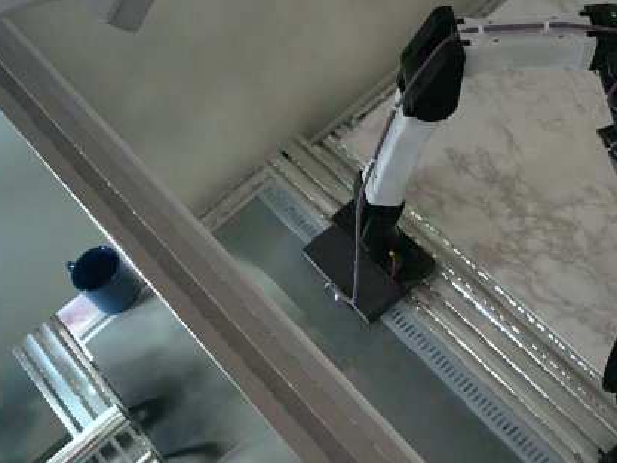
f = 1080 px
> Find the true width of the dark blue mug. (Unit: metres) Roughly is fine. Digits only.
0.1
> In this picture, how far from the camera is the dark blue mug? (Unit: metres) Roughly is fine. Digits only.
1.7
